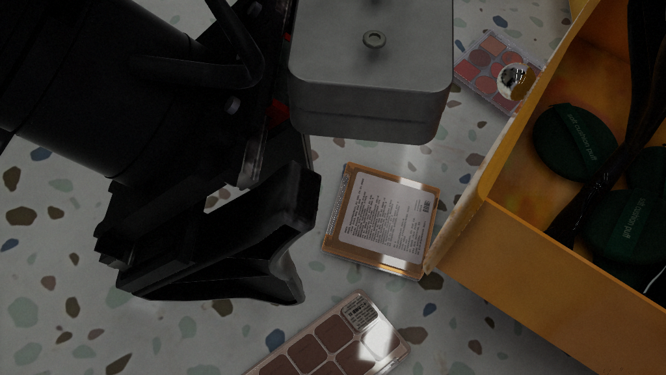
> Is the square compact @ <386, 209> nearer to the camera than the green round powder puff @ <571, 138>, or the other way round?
the green round powder puff
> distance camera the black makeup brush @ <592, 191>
~338 millimetres
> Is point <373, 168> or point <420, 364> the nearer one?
point <420, 364>
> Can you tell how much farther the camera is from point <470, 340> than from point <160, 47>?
~214 millimetres
